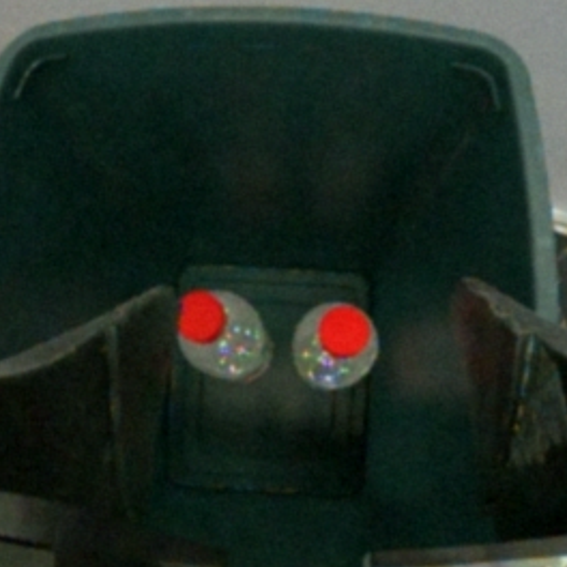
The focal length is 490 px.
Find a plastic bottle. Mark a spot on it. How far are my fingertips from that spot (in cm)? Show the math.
Where the fingertips would meet: pixel (310, 269), depth ≈ 13.7 cm
Plastic bottle: pixel (245, 359), depth ≈ 35.0 cm
Forward = object depth − fingertip depth = 35.0 − 13.7 = 21.3 cm
Right of the fingertips ≈ -6.8 cm
Down from the fingertips ≈ 3.2 cm
Straight-line distance = √(forward² + right² + down²) = √(21.3² + (-6.8)² + 3.2²) = 22.6 cm
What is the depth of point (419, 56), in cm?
20.5
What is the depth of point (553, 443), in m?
0.088
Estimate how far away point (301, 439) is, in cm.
50.8
